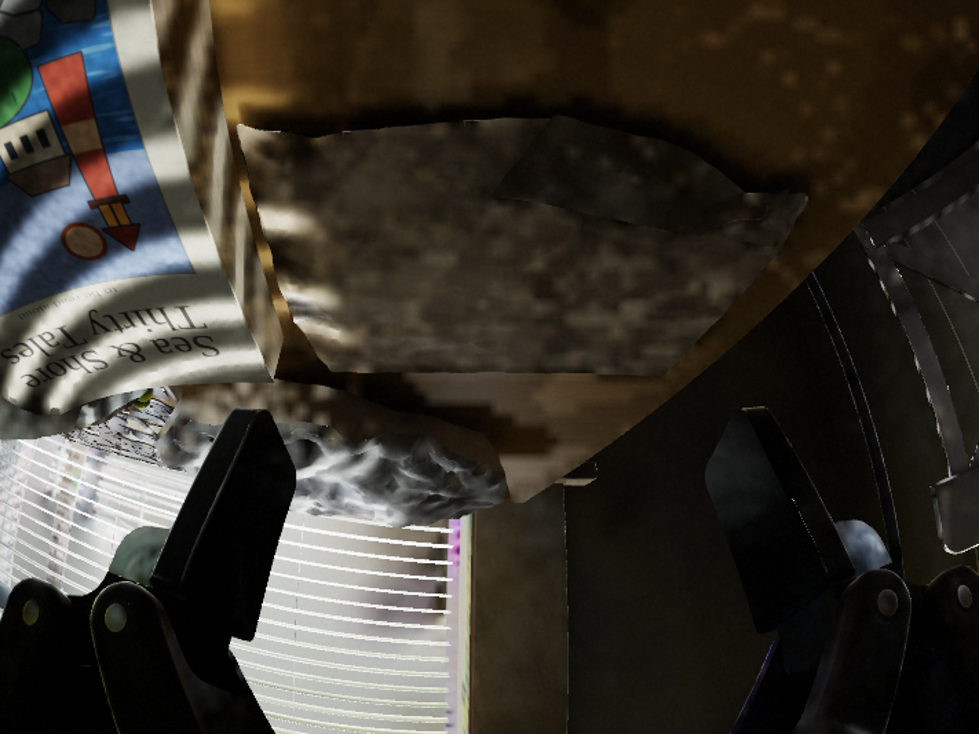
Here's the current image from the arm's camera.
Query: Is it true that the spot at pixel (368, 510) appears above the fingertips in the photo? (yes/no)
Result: No.
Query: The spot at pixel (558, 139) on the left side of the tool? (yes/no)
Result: No.
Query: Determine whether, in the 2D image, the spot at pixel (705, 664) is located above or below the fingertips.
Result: Below.
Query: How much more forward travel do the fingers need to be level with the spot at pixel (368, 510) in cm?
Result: 8.6 cm.
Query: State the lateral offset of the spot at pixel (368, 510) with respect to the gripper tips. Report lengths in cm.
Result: 8.1 cm left.
